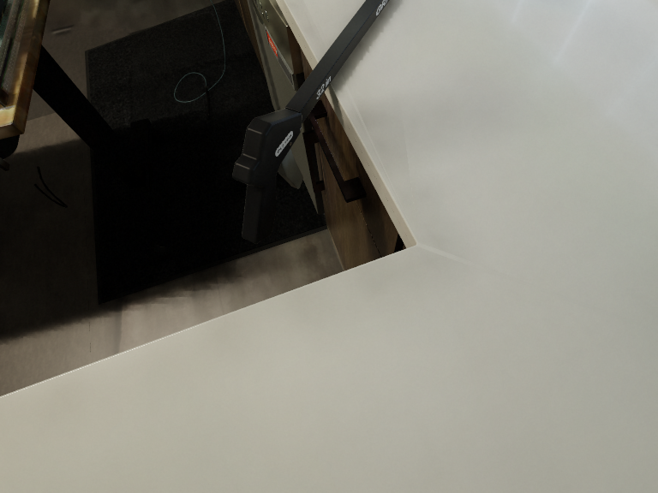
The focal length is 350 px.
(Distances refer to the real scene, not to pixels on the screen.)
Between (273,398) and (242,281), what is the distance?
102.7 cm

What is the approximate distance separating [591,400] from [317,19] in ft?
1.956

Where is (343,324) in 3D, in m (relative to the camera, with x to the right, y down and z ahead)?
(0.013, 0.074, 0.327)

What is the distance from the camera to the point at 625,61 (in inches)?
18.03

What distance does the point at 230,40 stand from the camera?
1.940m

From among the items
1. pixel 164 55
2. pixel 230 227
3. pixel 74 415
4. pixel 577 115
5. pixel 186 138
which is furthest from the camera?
pixel 164 55

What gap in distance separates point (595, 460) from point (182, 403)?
1.109ft

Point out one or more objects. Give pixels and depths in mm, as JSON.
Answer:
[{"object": "black grabber", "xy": [266, 149], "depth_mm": 388}]

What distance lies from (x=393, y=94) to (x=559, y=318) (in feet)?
1.073

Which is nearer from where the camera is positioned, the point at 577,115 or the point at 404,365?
the point at 404,365

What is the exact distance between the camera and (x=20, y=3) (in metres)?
0.860

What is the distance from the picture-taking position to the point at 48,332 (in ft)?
4.111

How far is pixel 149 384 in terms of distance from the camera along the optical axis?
1.031ft

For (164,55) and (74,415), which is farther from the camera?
(164,55)

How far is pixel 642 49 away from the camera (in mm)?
466

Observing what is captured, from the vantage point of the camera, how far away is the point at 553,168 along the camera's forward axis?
0.390 metres

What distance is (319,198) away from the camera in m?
1.114

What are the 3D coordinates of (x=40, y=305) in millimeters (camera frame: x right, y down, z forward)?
(-1082, 220, 1303)
